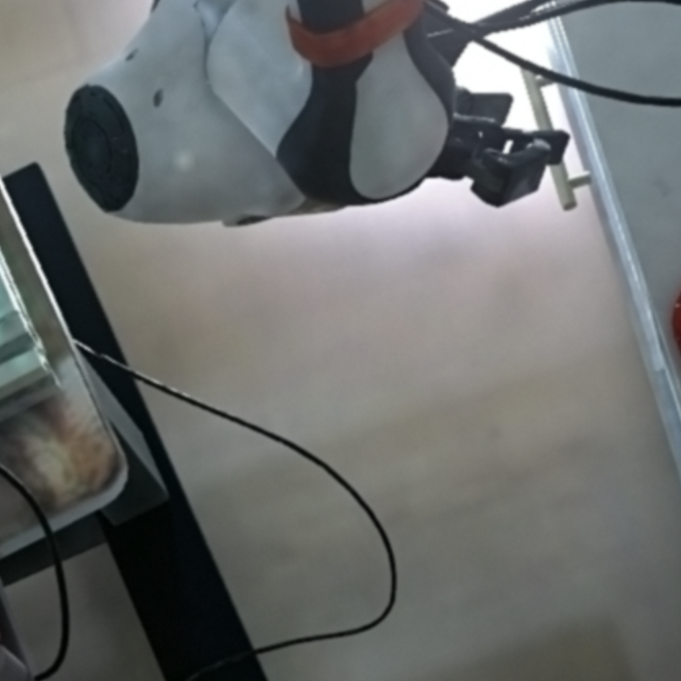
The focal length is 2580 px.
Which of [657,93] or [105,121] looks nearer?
[105,121]

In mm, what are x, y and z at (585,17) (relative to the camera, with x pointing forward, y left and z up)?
(1630, -155, 205)

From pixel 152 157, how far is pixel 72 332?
875mm

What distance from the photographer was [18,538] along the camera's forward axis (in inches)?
57.31

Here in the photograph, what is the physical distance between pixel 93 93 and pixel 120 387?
32.91 inches

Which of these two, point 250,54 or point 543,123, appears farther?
point 543,123

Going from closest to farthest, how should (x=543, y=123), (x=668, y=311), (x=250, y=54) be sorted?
1. (x=250, y=54)
2. (x=668, y=311)
3. (x=543, y=123)

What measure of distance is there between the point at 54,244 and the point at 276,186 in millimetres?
851

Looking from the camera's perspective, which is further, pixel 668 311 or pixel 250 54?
pixel 668 311

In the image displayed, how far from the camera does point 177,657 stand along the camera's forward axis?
207.4cm

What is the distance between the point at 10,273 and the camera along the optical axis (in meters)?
1.513

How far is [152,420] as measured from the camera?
7.133 ft

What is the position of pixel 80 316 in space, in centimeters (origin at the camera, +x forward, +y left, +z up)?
(221.6, 22.3, 2.1)

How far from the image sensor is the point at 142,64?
1.353 metres

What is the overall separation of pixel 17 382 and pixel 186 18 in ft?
0.782

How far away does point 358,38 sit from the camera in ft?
4.094

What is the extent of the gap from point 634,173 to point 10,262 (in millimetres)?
383

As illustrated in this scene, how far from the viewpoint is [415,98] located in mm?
1298

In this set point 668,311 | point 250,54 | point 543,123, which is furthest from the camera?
point 543,123

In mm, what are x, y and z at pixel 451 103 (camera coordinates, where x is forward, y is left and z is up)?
(1324, -57, 122)

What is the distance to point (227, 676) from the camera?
2058 mm

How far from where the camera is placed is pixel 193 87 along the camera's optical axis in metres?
1.360
